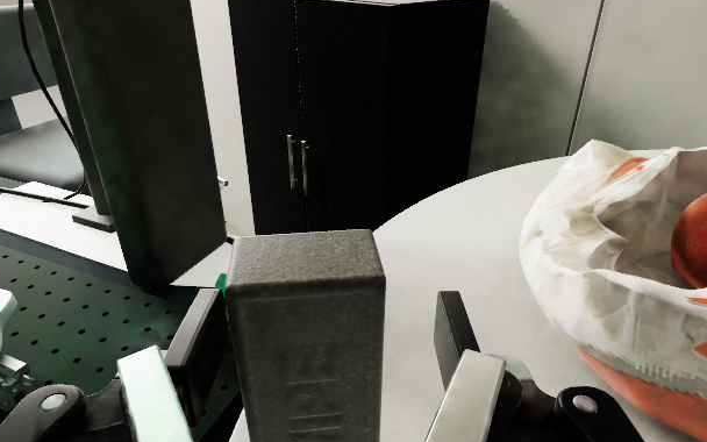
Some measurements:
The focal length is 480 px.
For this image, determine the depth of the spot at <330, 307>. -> 0.150 m
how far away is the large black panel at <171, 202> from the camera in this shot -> 0.460 m
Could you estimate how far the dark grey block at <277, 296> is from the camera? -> 0.144 m
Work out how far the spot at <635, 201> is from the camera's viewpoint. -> 0.345 m
